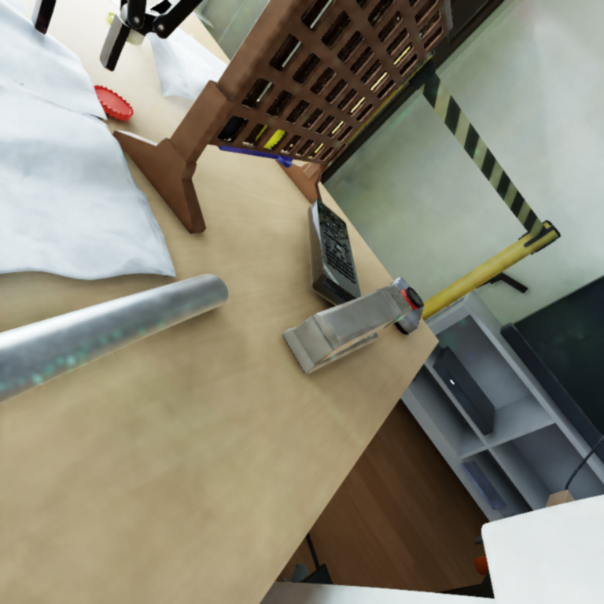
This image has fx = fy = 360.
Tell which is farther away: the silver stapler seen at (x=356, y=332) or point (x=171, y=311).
the silver stapler seen at (x=356, y=332)
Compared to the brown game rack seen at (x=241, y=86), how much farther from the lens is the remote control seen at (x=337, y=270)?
12.5 cm
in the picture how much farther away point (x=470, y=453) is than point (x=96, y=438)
151.6 cm
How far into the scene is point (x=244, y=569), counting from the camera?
15.9 cm
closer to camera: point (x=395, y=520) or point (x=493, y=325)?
point (x=395, y=520)
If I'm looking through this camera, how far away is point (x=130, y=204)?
23.5 cm
